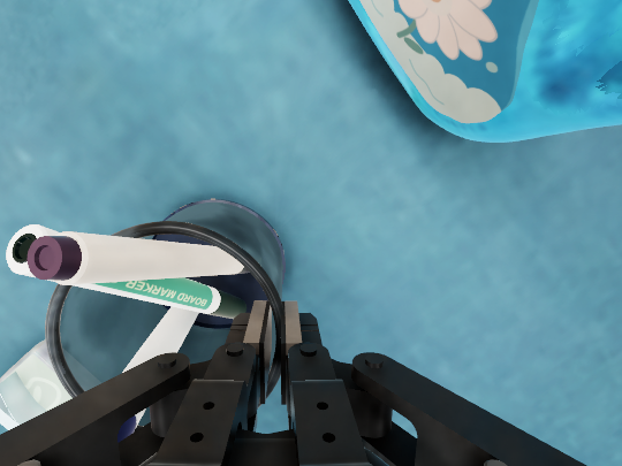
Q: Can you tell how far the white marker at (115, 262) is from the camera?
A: 10.1cm
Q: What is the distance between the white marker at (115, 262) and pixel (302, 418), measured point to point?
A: 6.6cm
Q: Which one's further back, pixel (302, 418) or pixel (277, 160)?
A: pixel (277, 160)
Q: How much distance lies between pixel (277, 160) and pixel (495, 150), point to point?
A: 12.7cm
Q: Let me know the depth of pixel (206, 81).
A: 20.9cm
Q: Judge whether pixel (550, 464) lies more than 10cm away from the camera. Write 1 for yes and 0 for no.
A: 0
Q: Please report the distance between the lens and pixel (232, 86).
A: 21.0cm
